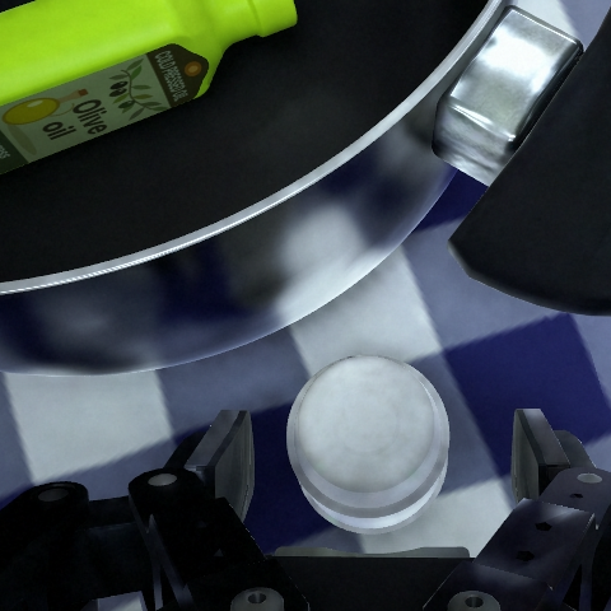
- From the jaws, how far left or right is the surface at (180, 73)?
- left by 6.4 centimeters
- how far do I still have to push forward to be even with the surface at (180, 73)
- around 6.5 centimeters
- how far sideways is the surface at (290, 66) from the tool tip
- left by 3.3 centimeters
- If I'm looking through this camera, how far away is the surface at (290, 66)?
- around 26.1 centimeters
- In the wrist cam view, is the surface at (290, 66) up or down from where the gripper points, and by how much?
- up by 9.9 centimeters
